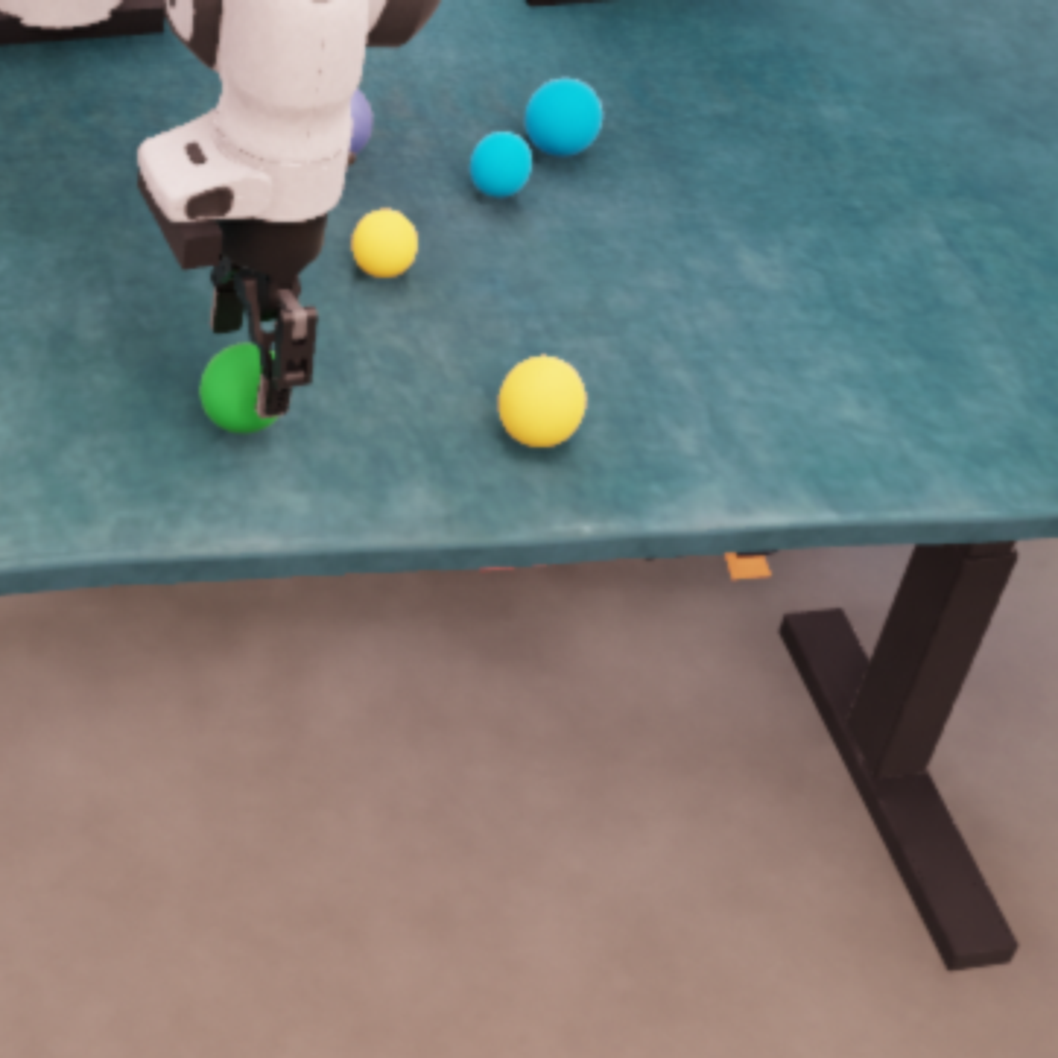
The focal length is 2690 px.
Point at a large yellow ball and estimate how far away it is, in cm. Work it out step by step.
Pixel: (545, 413)
Edges: (542, 356), (542, 447)
Size in the image = 447 - 356 = 91 px
True size ≈ 6.4 cm
Depth = focal length · true size / size in the image = 2690 · 6.4 / 91 = 189.2 cm
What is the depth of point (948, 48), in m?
2.377
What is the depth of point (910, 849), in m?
2.640
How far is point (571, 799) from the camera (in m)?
2.664
